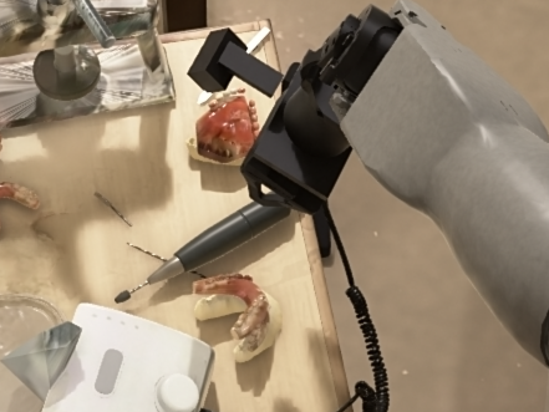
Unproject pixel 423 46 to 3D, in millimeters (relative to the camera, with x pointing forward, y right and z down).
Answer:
(1517, 99, -106)

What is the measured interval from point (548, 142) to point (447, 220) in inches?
4.07

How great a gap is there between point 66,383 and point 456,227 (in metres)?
0.435

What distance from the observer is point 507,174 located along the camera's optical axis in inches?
55.71

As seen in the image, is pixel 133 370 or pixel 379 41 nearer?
pixel 379 41

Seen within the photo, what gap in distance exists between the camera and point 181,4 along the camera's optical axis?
2.340 meters

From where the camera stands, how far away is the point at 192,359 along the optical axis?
178.3cm

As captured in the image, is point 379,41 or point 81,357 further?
point 81,357

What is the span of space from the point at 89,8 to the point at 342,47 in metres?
0.272

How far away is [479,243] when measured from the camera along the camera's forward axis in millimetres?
1406

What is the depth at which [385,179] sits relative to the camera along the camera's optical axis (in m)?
1.500

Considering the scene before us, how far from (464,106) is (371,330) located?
53.2 cm

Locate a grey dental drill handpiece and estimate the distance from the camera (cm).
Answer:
(222,235), 188.1 cm

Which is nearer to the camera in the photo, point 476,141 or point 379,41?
point 476,141

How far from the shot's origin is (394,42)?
1.586 meters

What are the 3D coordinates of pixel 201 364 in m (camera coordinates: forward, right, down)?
(1.786, -0.057, 0.124)

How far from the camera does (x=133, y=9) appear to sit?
1865 millimetres

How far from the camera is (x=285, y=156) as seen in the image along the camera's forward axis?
1.696m
